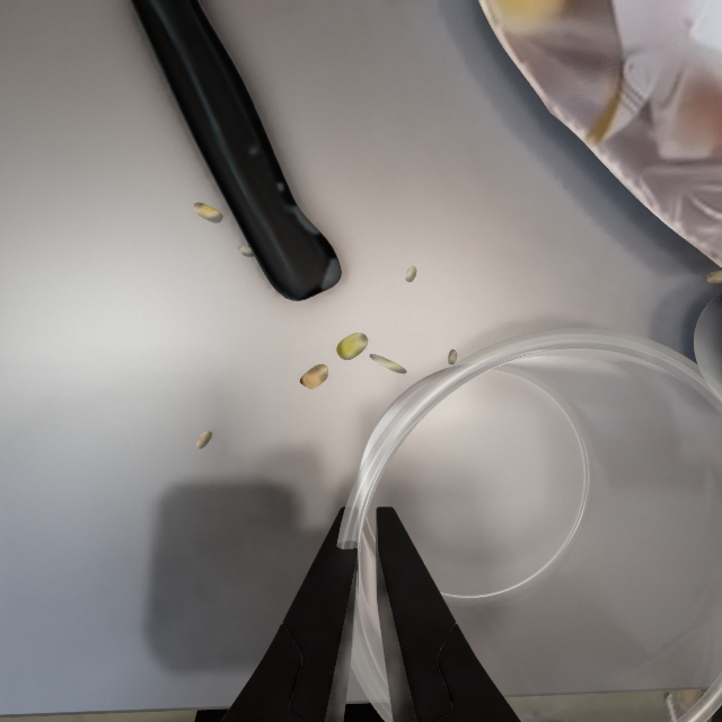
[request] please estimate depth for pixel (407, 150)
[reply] About 0.178 metres.
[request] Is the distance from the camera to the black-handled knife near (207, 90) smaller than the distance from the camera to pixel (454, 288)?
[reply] Yes
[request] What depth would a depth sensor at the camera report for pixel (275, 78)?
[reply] Looks like 0.170 metres.
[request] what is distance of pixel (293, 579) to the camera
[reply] 0.182 metres from the camera.
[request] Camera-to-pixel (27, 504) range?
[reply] Somewhere near 0.168 metres.
